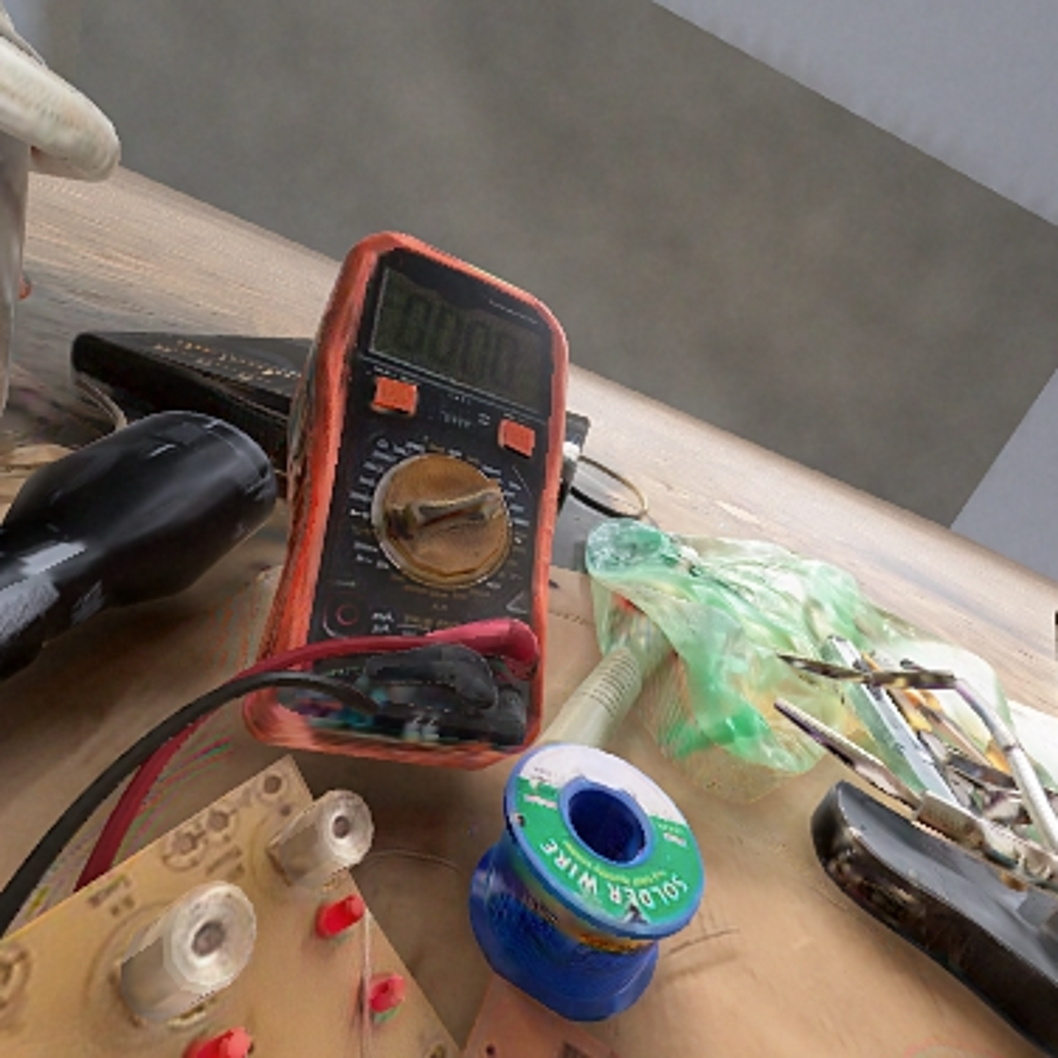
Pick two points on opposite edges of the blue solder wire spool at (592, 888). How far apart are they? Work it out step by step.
Physical span ≈ 4.4 cm
Opposite edges: (503, 830), (666, 936)
Span in the image = √((666 - 503)² + (936 - 830)²) = 194 px
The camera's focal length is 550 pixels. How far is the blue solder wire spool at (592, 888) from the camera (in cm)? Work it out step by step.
Depth = focal length × physical span / span in the image = 550 × 4.4 / 194 = 12.5 cm
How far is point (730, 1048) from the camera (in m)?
0.14
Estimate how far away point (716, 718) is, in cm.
21.2
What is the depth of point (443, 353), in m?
0.19
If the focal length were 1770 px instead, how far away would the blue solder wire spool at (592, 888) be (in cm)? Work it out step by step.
Depth = focal length × physical span / span in the image = 1770 × 4.4 / 194 = 40.1 cm
